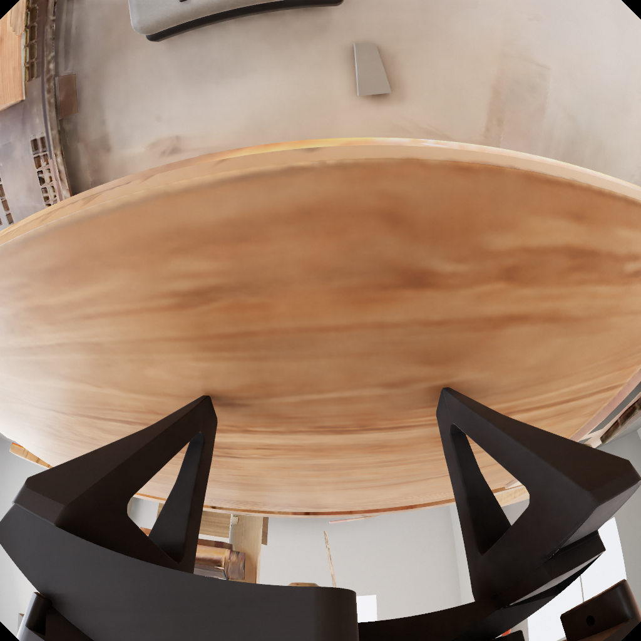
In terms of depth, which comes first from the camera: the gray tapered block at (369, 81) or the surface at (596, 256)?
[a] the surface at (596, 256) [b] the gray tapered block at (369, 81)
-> [a] the surface at (596, 256)
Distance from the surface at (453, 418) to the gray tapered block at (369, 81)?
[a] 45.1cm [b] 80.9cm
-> [b] 80.9cm
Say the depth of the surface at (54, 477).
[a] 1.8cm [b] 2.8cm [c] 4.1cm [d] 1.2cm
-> [c] 4.1cm
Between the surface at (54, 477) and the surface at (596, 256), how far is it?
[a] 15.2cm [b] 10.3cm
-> [a] 15.2cm
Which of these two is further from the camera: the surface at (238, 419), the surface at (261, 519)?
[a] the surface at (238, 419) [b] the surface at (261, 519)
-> [b] the surface at (261, 519)
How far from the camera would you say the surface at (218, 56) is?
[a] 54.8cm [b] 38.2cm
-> [a] 54.8cm
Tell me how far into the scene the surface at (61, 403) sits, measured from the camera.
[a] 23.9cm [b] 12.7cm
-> [b] 12.7cm
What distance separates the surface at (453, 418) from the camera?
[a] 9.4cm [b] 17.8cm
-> [a] 9.4cm
